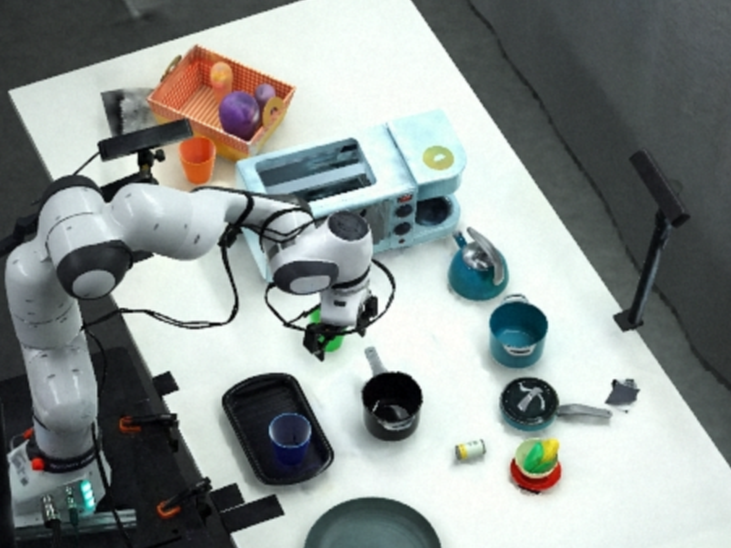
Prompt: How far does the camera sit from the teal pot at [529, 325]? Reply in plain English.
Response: 4.39 m or so.

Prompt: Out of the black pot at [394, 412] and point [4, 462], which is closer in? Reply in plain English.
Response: The closer one is point [4, 462].

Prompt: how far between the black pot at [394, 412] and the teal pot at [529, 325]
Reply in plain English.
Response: ~0.33 m

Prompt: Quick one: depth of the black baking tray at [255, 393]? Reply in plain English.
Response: The depth is 4.29 m.

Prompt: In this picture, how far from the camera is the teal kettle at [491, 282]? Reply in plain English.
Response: Estimated at 4.42 m.

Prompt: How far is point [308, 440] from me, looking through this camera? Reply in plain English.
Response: Approximately 4.15 m.

